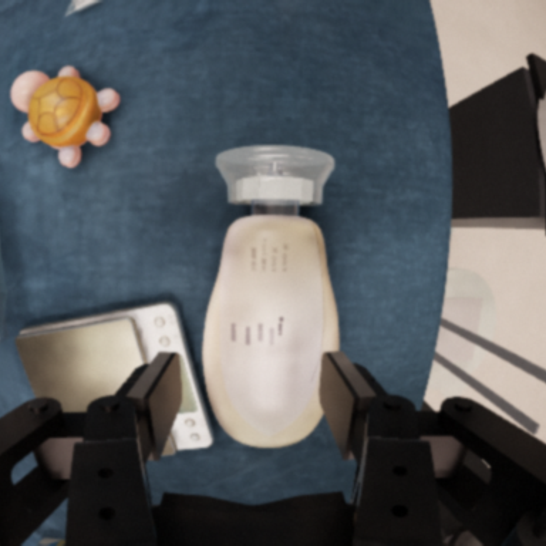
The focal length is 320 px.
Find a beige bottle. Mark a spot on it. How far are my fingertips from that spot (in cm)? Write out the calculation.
Where the fingertips would meet: pixel (250, 380), depth: about 11.1 cm
Beige bottle: pixel (268, 350), depth: about 14.1 cm
Forward = object depth - fingertip depth = 14.1 - 11.1 = 3.0 cm
Right of the fingertips: about 0.8 cm
Down from the fingertips: about -0.4 cm
Straight-line distance = sqrt(forward^2 + right^2 + down^2) = sqrt(3.0^2 + 0.8^2 + (-0.4)^2) = 3.1 cm
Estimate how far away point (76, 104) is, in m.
0.14
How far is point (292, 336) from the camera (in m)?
0.14
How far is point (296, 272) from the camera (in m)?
0.14
